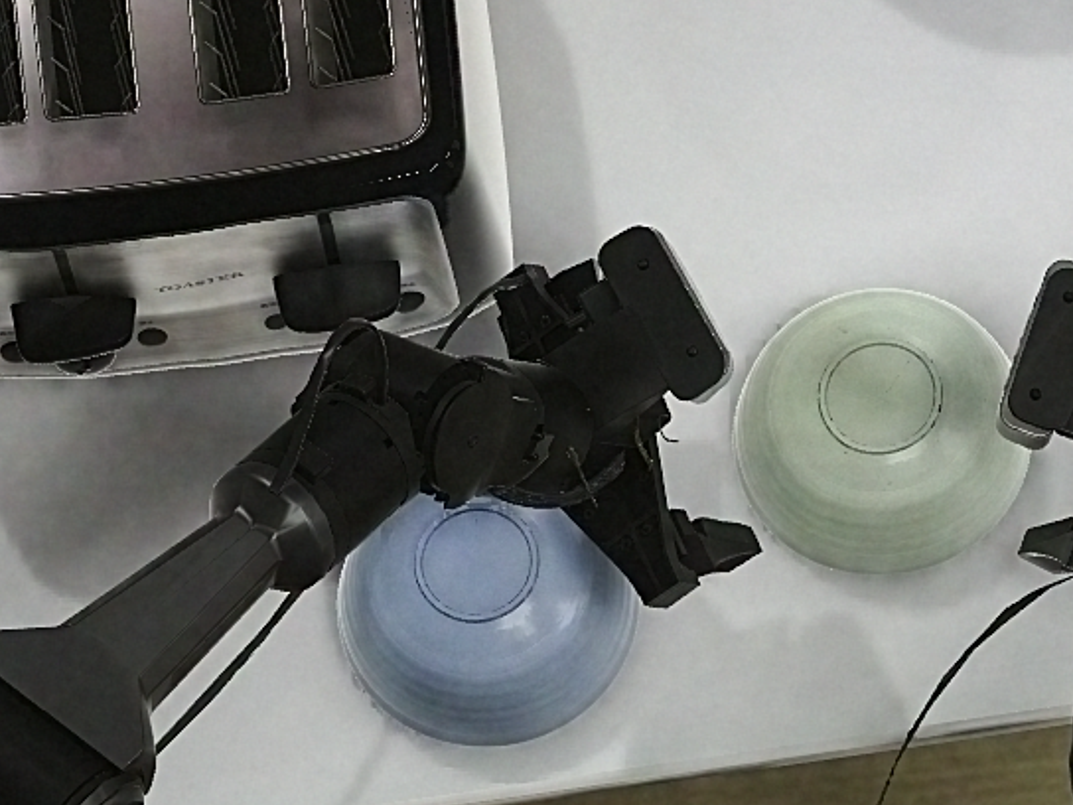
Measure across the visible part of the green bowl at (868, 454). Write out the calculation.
True span ≈ 12.4 cm
Edge pixels: (845, 294), (908, 571)
Span in pixels = √((908 − 845)² + (571 − 294)²) = 284 px
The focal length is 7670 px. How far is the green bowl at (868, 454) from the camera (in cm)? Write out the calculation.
Distance from the camera = focal length × true span / span in pixels = 7670 × 12.4 / 284 = 334.9 cm
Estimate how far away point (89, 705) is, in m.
2.963
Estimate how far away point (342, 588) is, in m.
3.329
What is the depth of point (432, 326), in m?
3.370
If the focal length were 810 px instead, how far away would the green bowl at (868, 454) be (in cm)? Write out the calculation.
Distance from the camera = focal length × true span / span in pixels = 810 × 12.4 / 284 = 35.4 cm
